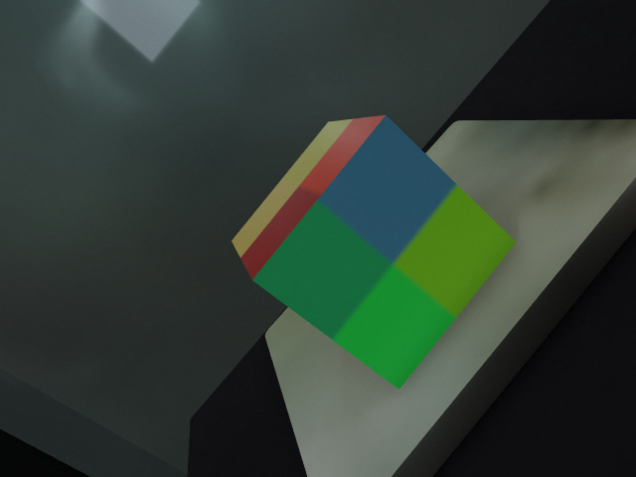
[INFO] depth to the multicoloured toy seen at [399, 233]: 126 millimetres.
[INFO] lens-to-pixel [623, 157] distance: 124 millimetres.
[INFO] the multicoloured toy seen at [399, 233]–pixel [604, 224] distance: 45 millimetres.
